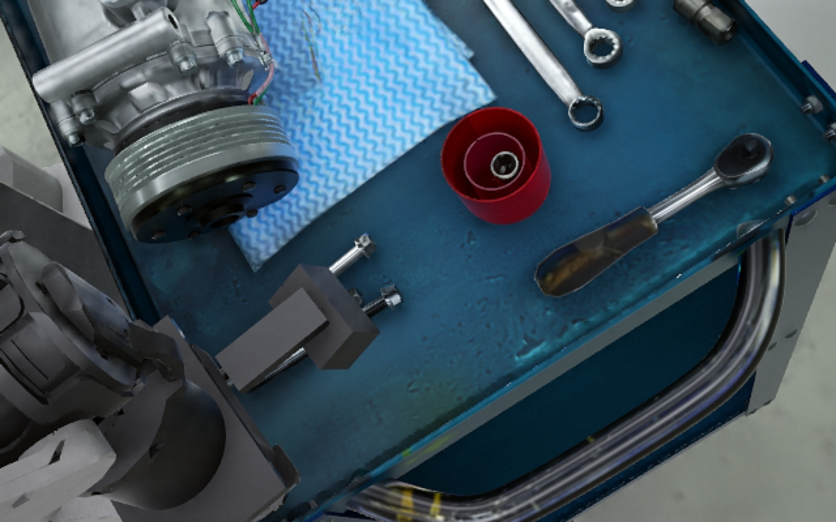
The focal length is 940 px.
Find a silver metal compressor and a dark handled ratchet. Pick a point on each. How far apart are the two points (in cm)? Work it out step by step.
Silver metal compressor: pixel (193, 136), depth ≈ 49.4 cm
Dark handled ratchet: pixel (591, 256), depth ≈ 49.6 cm
Gap across the image ≈ 21.9 cm
Depth gap = 49.6 - 49.4 = 0.2 cm
Straight-line distance = sqrt(gap across the image^2 + depth gap^2) = sqrt(21.9^2 + 0.2^2) = 21.9 cm
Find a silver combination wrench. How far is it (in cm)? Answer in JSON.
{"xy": [525, 43], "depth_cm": 56.4}
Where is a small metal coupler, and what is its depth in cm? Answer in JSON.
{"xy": [702, 17], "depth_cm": 52.8}
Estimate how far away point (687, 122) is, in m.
0.527
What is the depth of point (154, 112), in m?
0.504
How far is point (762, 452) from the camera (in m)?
1.186
